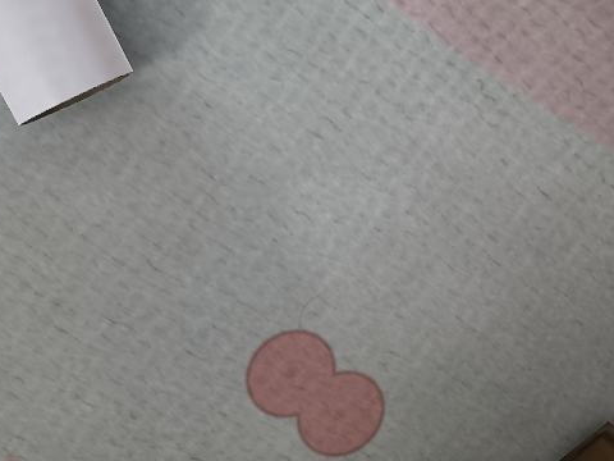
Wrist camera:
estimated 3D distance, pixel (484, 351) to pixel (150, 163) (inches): 6
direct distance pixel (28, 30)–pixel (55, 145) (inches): 2
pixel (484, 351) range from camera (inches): 13
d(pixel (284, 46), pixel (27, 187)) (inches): 4
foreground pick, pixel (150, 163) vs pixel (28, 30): pixel (28, 30)
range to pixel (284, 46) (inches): 12
